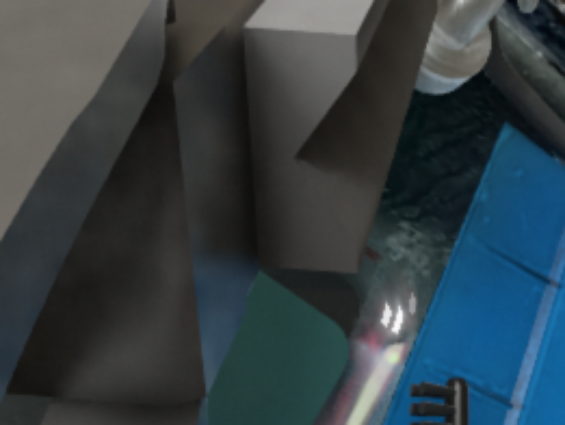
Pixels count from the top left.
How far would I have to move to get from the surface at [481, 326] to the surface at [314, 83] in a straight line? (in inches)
10.3 inches.
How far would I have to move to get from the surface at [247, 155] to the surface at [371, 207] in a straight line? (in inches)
0.5 inches.
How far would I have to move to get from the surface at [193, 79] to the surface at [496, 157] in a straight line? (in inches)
11.3 inches.
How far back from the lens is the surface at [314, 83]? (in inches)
2.4 inches.
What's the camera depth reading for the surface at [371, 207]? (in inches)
2.9 inches.
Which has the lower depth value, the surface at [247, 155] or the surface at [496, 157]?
The surface at [247, 155].
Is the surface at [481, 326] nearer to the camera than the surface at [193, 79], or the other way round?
The surface at [193, 79].
